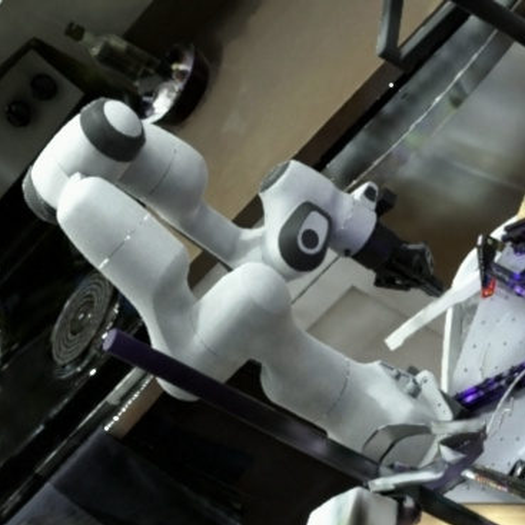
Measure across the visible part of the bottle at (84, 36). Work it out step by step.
Actual size ≈ 20.5 cm
Endpoints: (47, 15), (142, 70)
Size in pixels = √((142 - 47)² + (70 - 15)²) = 110 px
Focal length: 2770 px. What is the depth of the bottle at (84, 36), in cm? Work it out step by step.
Distance = focal length · actual size / size in pixels = 2770 · 20.5 / 110 = 516.2 cm
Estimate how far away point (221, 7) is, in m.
5.17
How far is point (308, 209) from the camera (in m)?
4.26
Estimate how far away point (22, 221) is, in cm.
542.3
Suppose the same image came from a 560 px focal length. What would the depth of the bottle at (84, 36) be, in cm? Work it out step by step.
Distance = focal length · actual size / size in pixels = 560 · 20.5 / 110 = 104.4 cm
